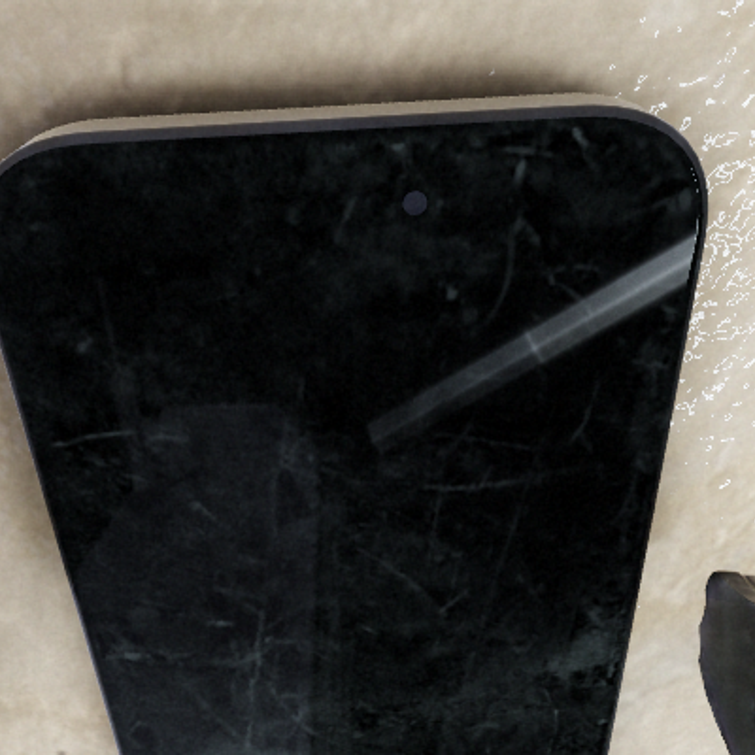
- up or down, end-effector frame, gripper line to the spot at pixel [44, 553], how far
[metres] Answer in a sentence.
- The spot at pixel [44, 553] is 0.003 metres up.
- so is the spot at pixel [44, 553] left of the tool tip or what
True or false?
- true
